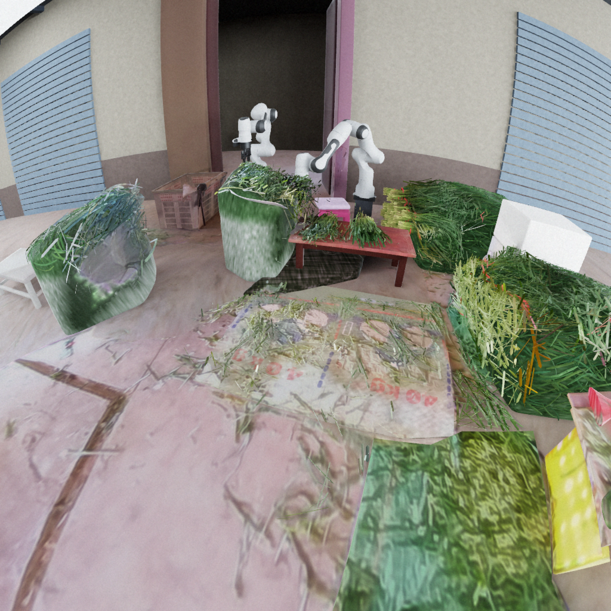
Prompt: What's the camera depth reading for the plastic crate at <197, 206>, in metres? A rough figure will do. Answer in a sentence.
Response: The camera is 2.3 meters from the plastic crate at <197, 206>.

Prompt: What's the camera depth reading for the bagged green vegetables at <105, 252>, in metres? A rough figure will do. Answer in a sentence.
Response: The camera is 1.2 meters from the bagged green vegetables at <105, 252>.

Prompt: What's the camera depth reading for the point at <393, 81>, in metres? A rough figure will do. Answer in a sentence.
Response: The camera is 2.2 meters from the point at <393, 81>.

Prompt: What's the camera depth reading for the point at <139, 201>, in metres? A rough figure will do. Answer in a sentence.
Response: The camera is 1.4 meters from the point at <139, 201>.

